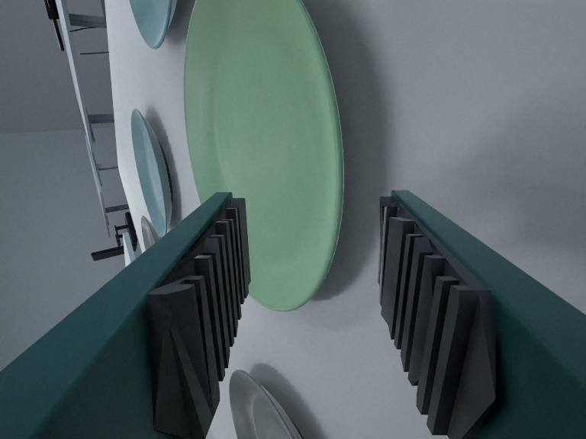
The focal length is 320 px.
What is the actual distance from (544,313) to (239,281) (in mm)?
53

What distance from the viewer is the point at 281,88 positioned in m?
0.152

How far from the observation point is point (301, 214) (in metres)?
0.162

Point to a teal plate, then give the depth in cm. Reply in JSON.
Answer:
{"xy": [155, 202], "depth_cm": 51.7}

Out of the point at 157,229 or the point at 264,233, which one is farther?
the point at 157,229

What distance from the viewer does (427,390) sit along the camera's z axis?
4.6 centimetres

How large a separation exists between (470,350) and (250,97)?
17.2 cm

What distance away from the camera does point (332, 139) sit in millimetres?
114

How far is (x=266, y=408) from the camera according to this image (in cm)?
27.4

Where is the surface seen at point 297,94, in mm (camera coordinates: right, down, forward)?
(2, -56, 143)

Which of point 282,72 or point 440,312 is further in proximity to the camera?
point 282,72

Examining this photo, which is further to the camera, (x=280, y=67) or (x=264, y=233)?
(x=264, y=233)

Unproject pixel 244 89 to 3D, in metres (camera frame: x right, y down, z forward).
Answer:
(-0.028, -0.075, 0.184)

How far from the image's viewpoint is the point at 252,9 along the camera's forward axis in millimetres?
152

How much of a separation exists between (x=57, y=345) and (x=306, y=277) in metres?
0.130

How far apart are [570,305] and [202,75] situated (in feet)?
0.764

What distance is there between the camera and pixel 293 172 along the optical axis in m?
0.160

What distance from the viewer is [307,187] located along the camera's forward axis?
0.153 meters
